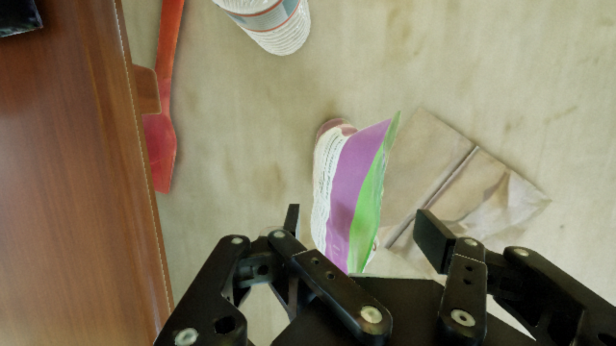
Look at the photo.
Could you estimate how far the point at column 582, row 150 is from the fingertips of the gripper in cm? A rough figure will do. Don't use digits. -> Thirty-one centimetres.
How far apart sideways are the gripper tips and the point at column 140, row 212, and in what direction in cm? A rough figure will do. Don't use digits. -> Left fifteen centimetres.
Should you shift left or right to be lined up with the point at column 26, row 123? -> Left.
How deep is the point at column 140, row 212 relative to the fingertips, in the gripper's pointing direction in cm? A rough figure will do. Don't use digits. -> One centimetre.
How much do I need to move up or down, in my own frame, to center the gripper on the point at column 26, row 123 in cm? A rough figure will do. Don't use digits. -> Up six centimetres.
